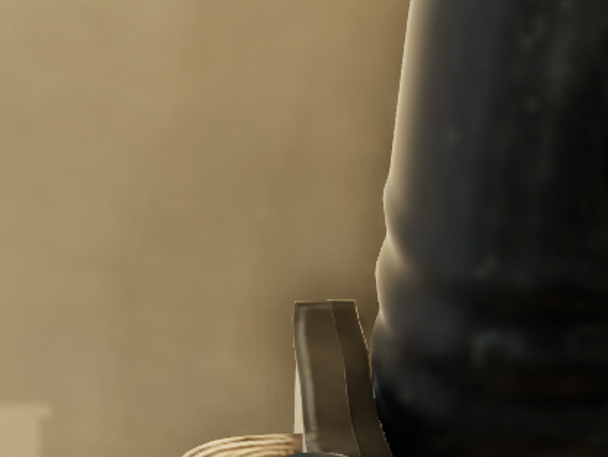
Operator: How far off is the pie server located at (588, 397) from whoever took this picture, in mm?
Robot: Its depth is about 140 mm.
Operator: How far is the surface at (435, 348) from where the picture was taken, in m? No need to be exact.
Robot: The depth is 0.14 m.
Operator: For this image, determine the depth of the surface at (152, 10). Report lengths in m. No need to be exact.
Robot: Its depth is about 0.18 m.
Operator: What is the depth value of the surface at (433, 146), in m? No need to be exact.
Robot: Roughly 0.13 m from the viewpoint.
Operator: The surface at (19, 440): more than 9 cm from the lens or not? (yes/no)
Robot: Yes.
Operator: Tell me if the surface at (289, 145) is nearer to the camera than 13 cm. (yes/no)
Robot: No.
